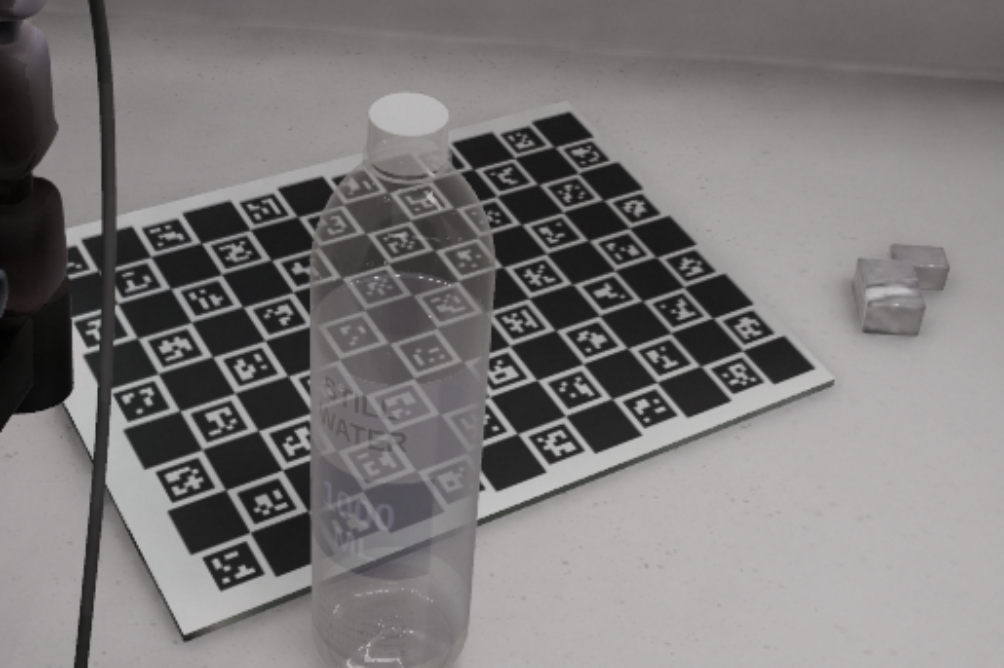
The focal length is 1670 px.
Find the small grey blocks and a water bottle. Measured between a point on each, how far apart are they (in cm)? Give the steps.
Small grey blocks: pixel (905, 281), depth ≈ 100.7 cm
Water bottle: pixel (392, 540), depth ≈ 68.7 cm
Offset in the image plane ≈ 28.1 cm
Depth offset = 100.7 − 68.7 = 32.0 cm
Total distance = √(offset in the image plane² + depth offset²) = √(28.1² + 32.0²) = 42.6 cm
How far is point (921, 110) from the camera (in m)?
1.222
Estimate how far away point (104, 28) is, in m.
0.473
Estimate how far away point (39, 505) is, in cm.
82.2
